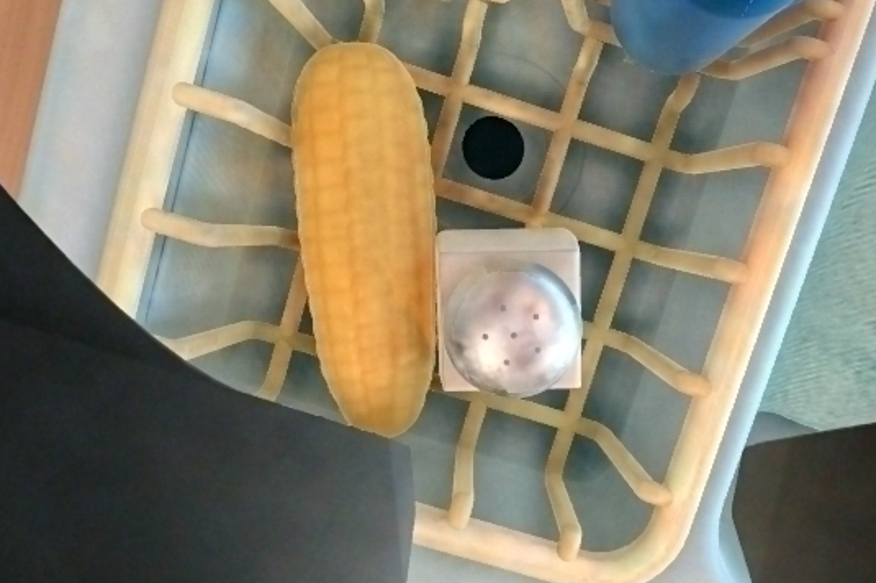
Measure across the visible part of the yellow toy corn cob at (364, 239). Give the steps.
Physical span ≈ 3.1 cm
Endpoints: (301, 245), (435, 234)
Apparent span = √((435 - 301)² + (245 - 234)²) = 134 px
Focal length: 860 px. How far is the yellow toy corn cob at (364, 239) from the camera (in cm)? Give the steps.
Distance = focal length · physical span / apparent span = 860 · 3.1 / 134 = 19.9 cm
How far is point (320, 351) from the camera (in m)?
0.20
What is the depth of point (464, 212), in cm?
23.2
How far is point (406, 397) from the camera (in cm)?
20.2
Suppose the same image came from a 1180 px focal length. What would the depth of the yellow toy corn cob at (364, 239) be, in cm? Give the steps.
Distance = focal length · physical span / apparent span = 1180 · 3.1 / 134 = 27.3 cm
